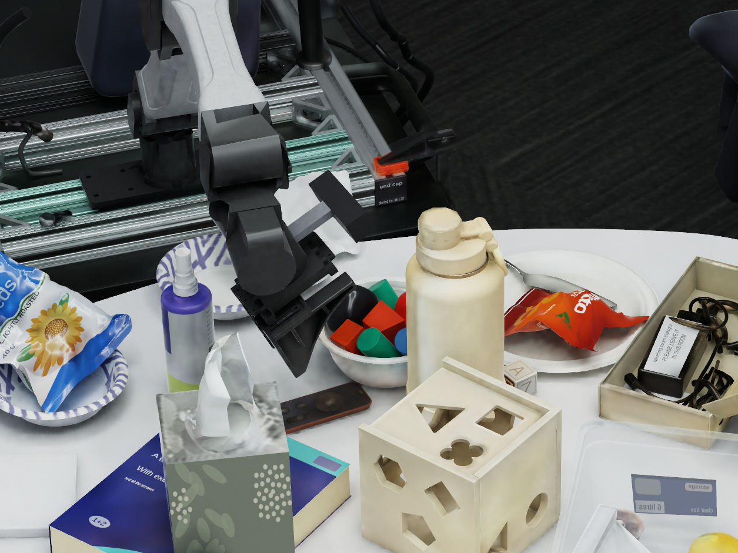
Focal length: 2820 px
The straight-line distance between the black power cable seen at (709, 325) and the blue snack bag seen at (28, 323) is 0.72 m.
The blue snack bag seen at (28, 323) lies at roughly 2.93 m from the camera.
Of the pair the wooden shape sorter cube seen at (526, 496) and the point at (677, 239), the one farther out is the point at (677, 239).
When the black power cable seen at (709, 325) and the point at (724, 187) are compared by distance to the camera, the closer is the black power cable seen at (709, 325).
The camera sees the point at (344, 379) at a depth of 2.97 m.
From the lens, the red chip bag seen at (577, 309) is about 2.97 m away.
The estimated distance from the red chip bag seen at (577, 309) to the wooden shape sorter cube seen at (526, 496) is 0.34 m.
